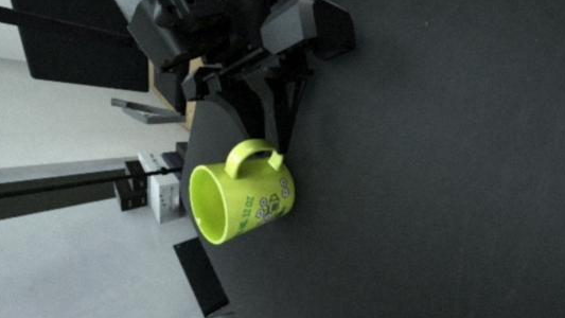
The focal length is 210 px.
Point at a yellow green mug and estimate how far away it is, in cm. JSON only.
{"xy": [222, 212], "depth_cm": 26.7}
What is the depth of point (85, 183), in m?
0.863
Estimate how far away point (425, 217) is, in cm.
16.7
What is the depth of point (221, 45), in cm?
17.1
